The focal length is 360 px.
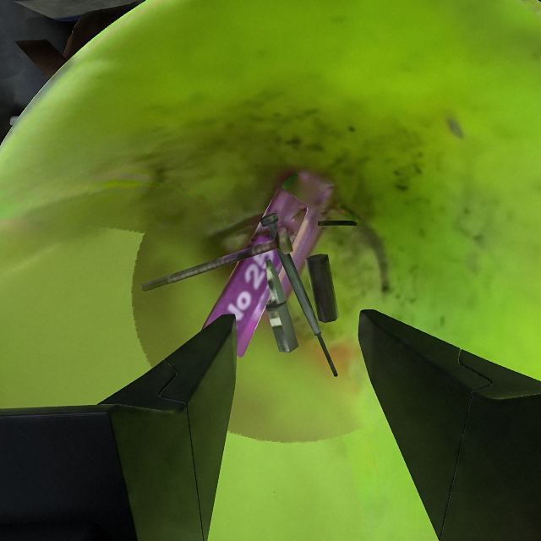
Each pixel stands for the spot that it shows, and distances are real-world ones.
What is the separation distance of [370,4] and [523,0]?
31 millimetres

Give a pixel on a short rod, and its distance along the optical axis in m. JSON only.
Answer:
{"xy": [325, 302], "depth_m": 0.149}

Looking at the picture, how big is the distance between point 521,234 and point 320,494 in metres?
0.12

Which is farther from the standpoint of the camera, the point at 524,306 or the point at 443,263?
the point at 443,263

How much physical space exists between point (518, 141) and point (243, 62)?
7.8 centimetres

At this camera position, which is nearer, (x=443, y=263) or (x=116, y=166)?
(x=116, y=166)

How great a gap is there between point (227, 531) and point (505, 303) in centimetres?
12.3

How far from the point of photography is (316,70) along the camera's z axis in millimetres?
104

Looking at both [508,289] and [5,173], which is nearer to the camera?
[5,173]

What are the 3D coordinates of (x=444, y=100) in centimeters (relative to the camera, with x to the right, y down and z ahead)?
(4.9, -4.9, 10.3)

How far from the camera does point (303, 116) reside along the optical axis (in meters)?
0.12

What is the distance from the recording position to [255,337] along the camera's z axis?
16.2cm

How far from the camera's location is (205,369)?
71 mm

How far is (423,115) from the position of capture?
0.363ft

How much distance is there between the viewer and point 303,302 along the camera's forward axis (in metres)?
0.14

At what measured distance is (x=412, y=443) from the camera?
0.265 feet

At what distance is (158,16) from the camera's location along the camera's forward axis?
0.247 feet

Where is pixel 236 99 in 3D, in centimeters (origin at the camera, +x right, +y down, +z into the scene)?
(-1.0, -5.2, 11.0)
